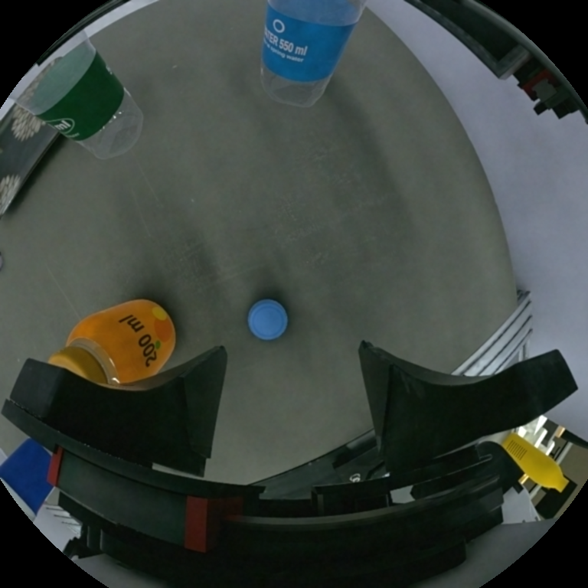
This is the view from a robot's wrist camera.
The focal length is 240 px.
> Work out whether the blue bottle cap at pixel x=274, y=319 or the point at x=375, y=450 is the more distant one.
the point at x=375, y=450
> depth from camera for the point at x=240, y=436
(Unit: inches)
~8.6 inches
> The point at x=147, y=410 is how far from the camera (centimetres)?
~6.1 centimetres
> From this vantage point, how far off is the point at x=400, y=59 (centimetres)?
~18.8 centimetres
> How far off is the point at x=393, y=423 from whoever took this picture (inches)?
~3.6 inches
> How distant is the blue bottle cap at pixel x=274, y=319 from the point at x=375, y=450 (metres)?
~0.199 metres
